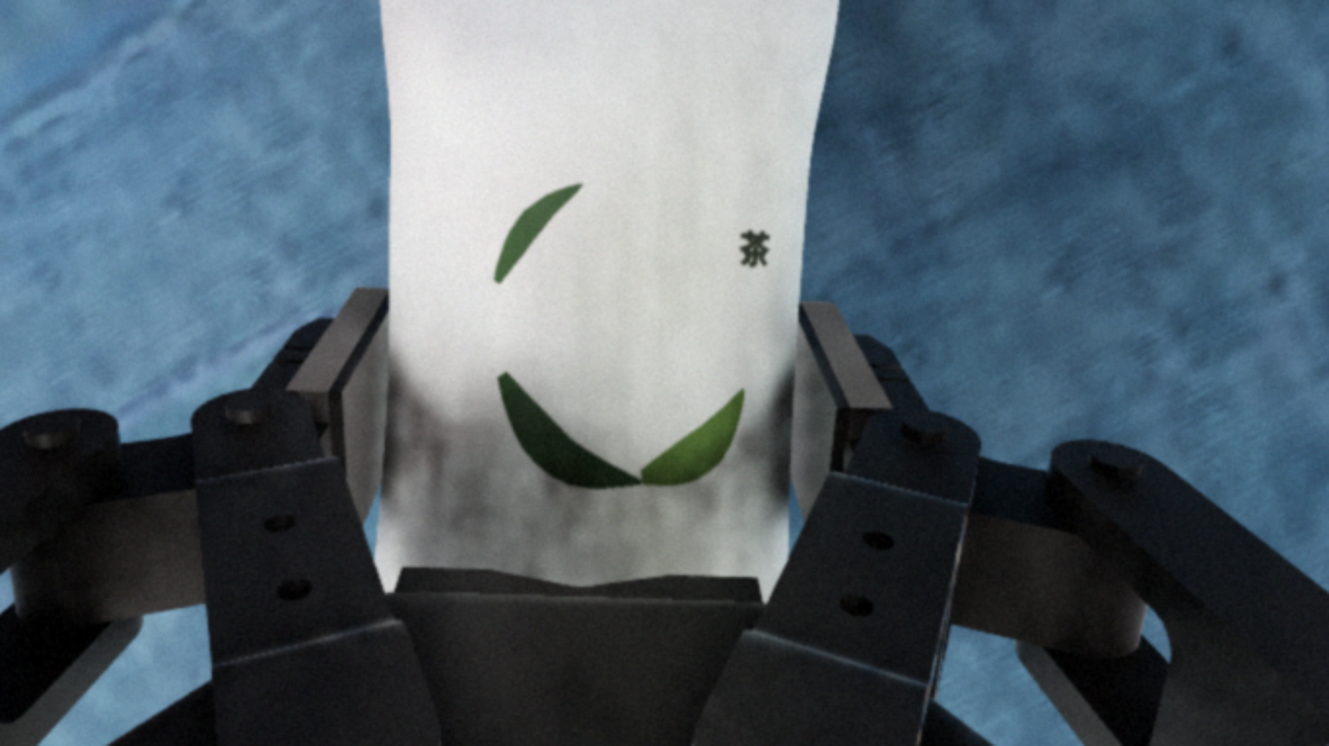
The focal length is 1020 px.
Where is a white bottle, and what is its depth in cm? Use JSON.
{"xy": [634, 123], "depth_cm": 11.6}
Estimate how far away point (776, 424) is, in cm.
12.9
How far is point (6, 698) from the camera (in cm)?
9.5
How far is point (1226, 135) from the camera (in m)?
0.206
